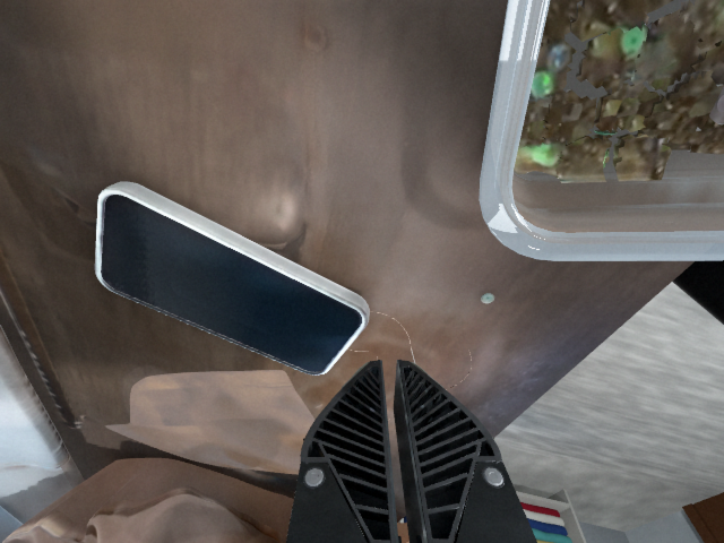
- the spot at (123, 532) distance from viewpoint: 0.27 m
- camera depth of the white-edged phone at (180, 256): 0.18 m
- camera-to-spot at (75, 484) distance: 0.34 m
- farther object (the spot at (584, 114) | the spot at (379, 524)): the spot at (584, 114)
